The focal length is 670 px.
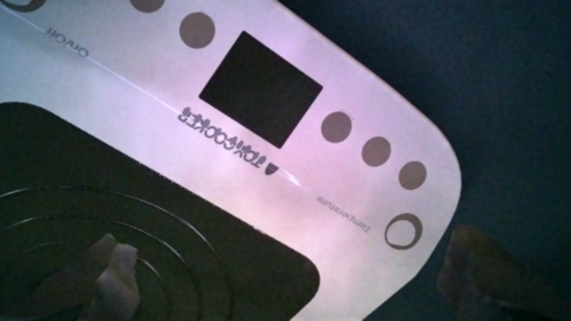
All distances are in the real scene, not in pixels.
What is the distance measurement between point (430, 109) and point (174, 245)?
0.304ft

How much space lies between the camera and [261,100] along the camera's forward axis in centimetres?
17.8

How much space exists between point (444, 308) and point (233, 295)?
10.2 cm

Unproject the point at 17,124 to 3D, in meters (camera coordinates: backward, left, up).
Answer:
(-0.172, 0.069, 0.009)

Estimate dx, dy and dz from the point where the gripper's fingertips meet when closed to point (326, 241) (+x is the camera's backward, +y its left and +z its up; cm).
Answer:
(-5.9, -1.2, -0.4)

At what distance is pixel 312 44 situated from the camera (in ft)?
0.58

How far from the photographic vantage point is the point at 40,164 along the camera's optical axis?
18.0cm

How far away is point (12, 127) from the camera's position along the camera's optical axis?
0.17 m

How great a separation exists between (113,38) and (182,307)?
3.59 inches

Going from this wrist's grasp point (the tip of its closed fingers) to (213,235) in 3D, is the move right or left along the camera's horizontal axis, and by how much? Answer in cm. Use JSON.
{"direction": "left", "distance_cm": 2.2}

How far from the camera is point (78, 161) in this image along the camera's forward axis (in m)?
0.18

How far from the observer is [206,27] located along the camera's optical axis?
0.17 metres

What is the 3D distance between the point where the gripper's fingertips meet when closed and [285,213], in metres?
0.05

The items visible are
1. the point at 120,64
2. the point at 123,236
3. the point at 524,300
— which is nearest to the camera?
the point at 524,300

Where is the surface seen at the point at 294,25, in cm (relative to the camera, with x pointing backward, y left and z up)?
(-17.4, -0.2, 3.5)

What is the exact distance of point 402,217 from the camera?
202 millimetres

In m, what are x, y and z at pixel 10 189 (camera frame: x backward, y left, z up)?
(-0.183, 0.075, -0.008)

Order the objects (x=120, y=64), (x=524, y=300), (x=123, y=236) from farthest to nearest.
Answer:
(x=123, y=236) → (x=120, y=64) → (x=524, y=300)

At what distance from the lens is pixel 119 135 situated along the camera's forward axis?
0.18 metres

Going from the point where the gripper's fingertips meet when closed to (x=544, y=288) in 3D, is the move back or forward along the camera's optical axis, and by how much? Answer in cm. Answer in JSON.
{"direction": "back", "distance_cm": 2.8}

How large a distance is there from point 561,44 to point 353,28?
0.07 meters

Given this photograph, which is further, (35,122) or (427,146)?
(427,146)

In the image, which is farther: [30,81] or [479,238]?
[30,81]

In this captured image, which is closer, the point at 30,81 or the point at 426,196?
the point at 30,81

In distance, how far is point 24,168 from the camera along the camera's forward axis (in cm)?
18.0

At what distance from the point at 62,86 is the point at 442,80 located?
11.6 cm
